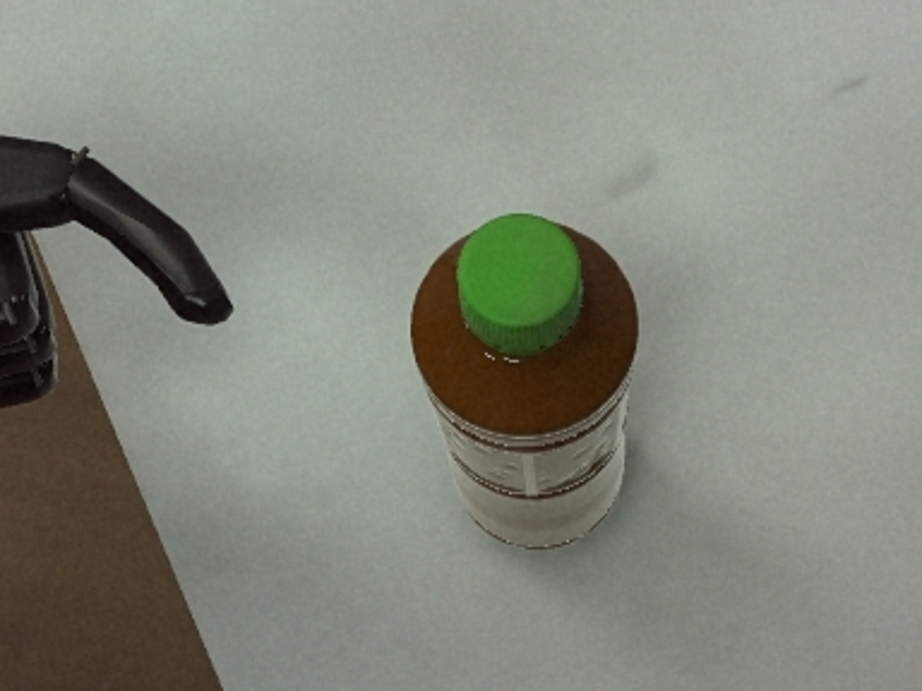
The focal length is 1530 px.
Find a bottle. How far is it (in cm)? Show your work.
Location: (560, 413)
Edges: (423, 386), (629, 386)
Size in the image = 629 - 423 = 206 px
Real size ≈ 5.5 cm
Distance = focal length * real size / size in the image = 1530 * 5.5 / 206 = 40.8 cm
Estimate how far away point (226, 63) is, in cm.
63.3
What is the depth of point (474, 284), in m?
0.369
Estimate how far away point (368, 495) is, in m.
0.572
